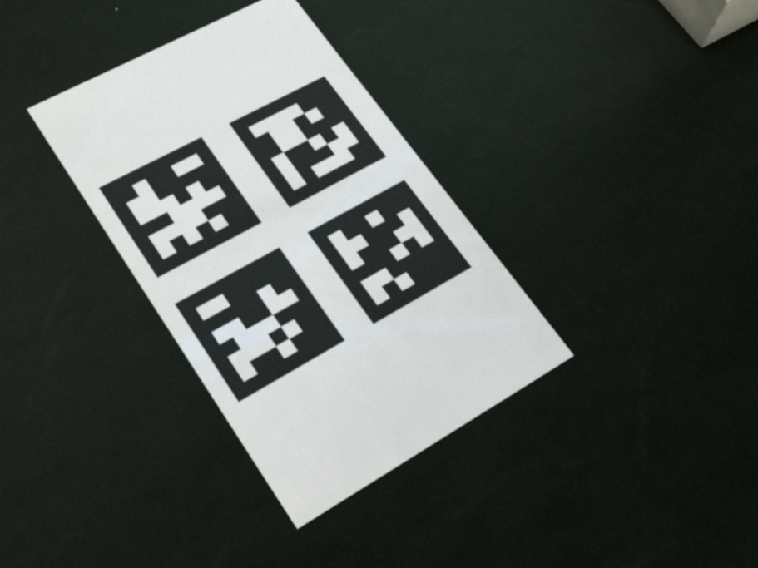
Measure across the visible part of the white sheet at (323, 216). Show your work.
Real size ≈ 12.7 cm
Edges: (163, 320), (417, 157)
Apparent size = sqrt((417 - 163)^2 + (320 - 157)^2) = 302 px
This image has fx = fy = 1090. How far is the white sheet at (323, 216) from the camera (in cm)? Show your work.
Depth = focal length * real size / apparent size = 1090 * 12.7 / 302 = 45.8 cm
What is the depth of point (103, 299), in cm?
42.1
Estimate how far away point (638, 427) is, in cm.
41.4
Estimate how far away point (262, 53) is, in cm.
47.3
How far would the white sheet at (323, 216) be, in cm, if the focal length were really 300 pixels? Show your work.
Depth = focal length * real size / apparent size = 300 * 12.7 / 302 = 12.6 cm
